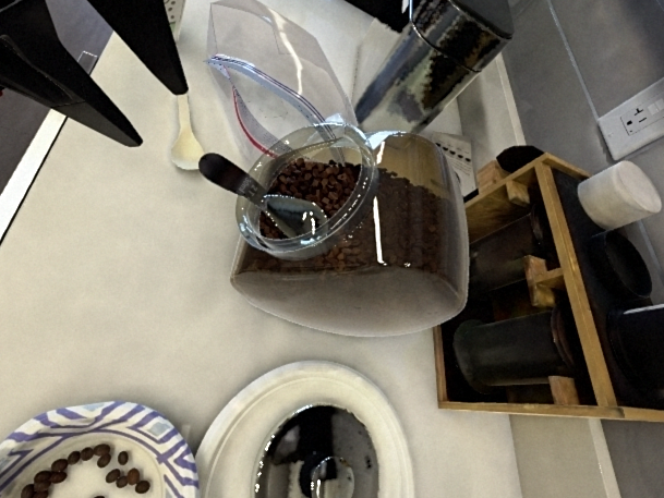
measured depth of the black spoon near x=306, y=214: 30.8 cm
measured depth of the glass container near x=378, y=289: 24.1 cm
measured depth of the short black cylinder near x=634, y=282: 33.2 cm
measured depth of the patterned paper bowl near x=153, y=441: 25.9 cm
measured depth of the clear zip bag near x=317, y=95: 37.8 cm
measured depth of pixel x=195, y=350: 31.9 cm
pixel x=237, y=484 z distance from camera: 29.2 cm
3D distance between the clear zip bag near x=317, y=95 and the glass container near x=378, y=289: 25.3 cm
